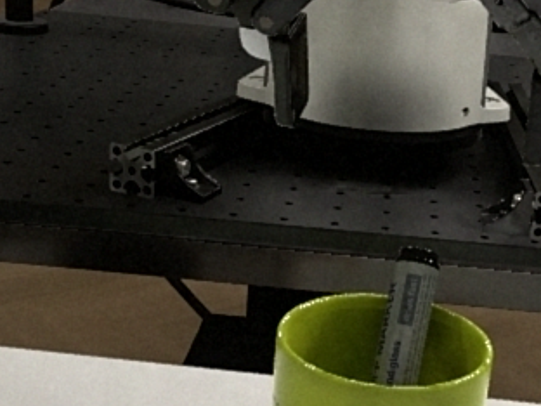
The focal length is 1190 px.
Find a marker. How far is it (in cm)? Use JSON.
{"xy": [408, 354], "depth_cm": 47.6}
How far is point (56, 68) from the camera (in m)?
0.994
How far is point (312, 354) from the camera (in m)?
0.494
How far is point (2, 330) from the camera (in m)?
2.183
